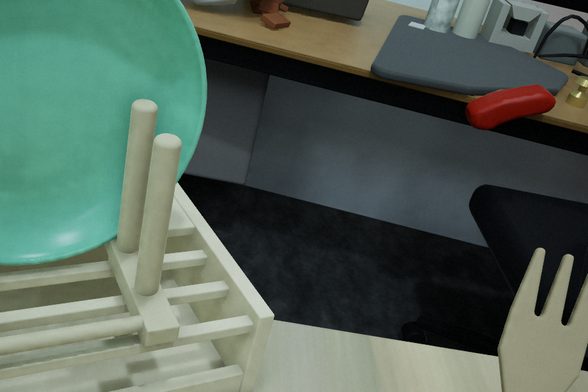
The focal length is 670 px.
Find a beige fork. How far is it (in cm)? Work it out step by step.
Location: (534, 347)
Edge pixels: (503, 331), (585, 352)
Apparent size = √((585 - 503)² + (352 - 331)²) = 85 px
Actual size ≈ 2.6 cm
Distance from the camera = focal length × actual size / apparent size = 670 × 2.6 / 85 = 20.5 cm
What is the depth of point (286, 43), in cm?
134.4
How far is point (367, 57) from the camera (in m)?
1.383
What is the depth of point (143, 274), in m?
0.239
